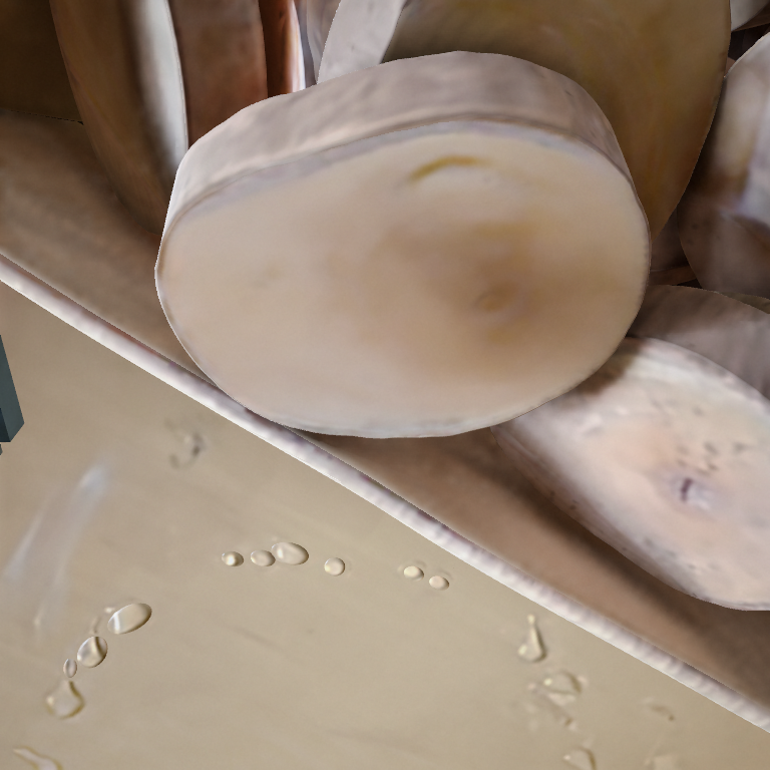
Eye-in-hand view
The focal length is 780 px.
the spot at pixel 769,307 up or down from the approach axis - Down.
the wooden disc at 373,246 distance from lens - 10.6 centimeters.
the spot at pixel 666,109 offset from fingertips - Right: 4.9 centimeters, then up: 1.1 centimeters, then forward: 6.5 centimeters.
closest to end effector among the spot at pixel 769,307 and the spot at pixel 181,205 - The spot at pixel 181,205.
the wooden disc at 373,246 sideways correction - Left: 0.2 centimeters.
